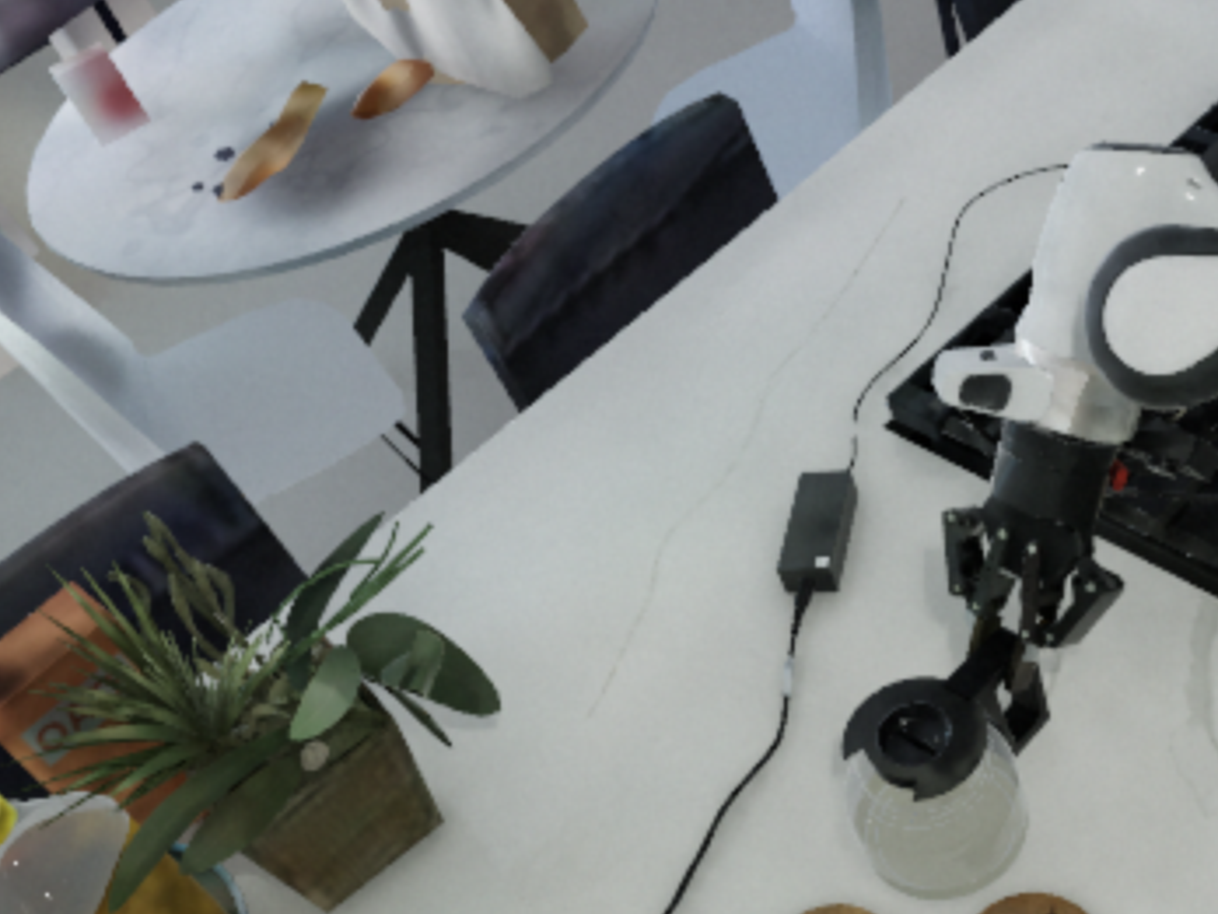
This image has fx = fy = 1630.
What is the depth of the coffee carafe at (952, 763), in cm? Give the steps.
Physical span ≈ 14.0 cm
Opposite edges: (909, 679), (1007, 870)
Apparent span = √((1007 − 909)² + (870 − 679)²) = 215 px
Depth = focal length × physical span / apparent span = 1630 × 14.0 / 215 = 106.1 cm
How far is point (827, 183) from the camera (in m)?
1.74
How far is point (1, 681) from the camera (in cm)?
120.6
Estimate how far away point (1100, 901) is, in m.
1.09
